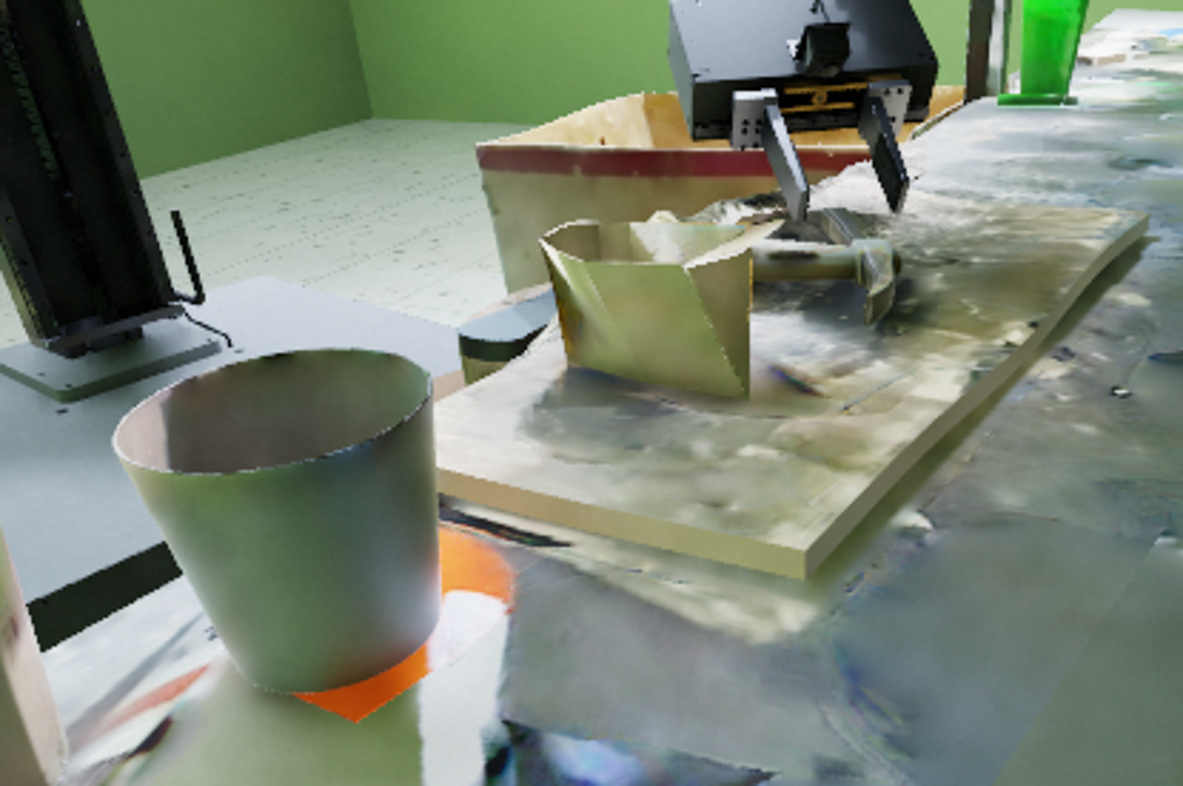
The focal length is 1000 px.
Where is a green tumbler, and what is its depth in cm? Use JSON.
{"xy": [1064, 9], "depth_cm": 105.4}
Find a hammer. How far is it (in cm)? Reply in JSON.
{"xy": [819, 260], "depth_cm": 54.3}
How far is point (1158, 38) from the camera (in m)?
1.488
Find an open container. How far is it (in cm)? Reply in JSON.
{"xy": [696, 274], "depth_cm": 41.1}
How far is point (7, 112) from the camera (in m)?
0.958
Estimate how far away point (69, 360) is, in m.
1.069
